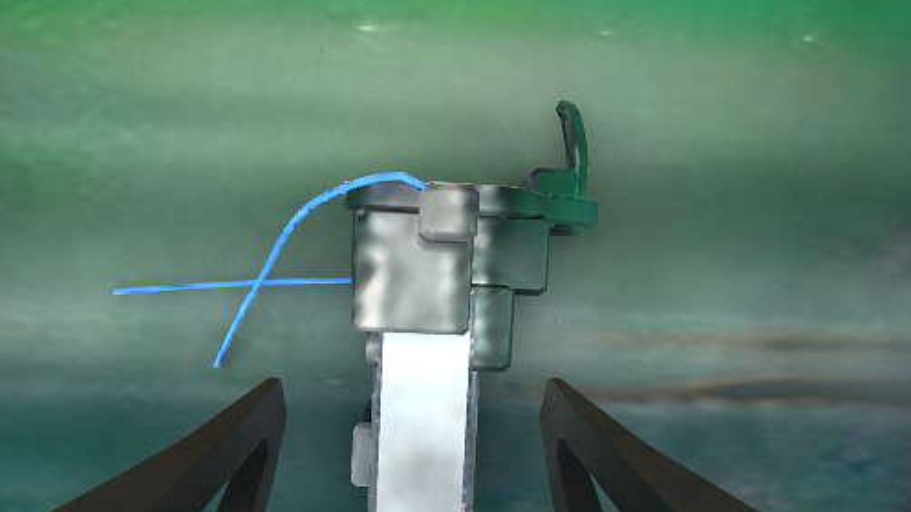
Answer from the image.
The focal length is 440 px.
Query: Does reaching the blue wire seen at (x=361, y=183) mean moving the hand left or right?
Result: For the blue wire seen at (x=361, y=183), it's left.
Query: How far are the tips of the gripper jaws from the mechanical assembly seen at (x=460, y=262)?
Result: 39 mm from the fingertips.
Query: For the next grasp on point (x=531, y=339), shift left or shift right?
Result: Right!
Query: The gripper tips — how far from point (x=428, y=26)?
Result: The fingertips are 144 mm from point (x=428, y=26).
